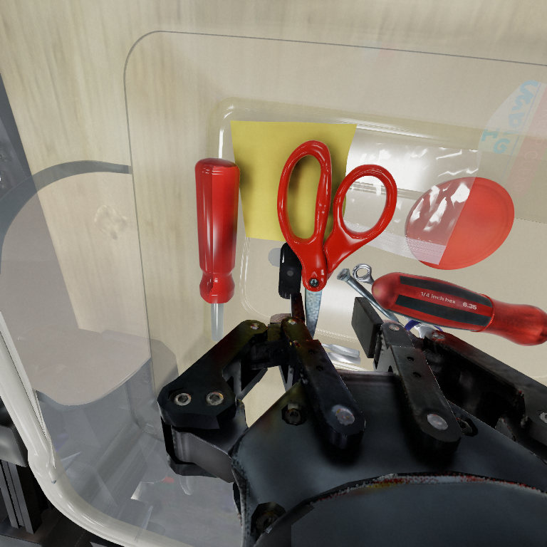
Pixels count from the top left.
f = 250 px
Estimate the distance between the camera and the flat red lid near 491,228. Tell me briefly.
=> Around 15.5 centimeters.
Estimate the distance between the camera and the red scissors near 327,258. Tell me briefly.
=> Around 17.0 centimeters.
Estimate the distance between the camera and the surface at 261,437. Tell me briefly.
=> Around 7.0 centimeters.
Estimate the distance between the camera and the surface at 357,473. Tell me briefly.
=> Around 6.1 centimeters.
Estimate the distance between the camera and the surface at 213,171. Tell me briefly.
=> Around 14.8 centimeters.
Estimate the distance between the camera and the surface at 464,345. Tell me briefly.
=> Around 10.8 centimeters.
